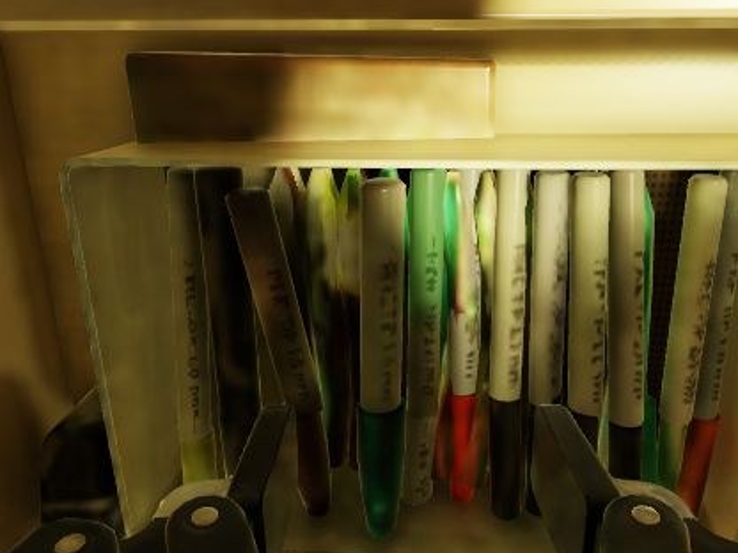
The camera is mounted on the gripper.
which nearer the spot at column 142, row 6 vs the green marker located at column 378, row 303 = the spot at column 142, row 6
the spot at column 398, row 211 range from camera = 7.8 in
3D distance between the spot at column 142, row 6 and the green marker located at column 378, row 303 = 4.9 in
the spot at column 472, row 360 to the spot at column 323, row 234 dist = 2.9 in
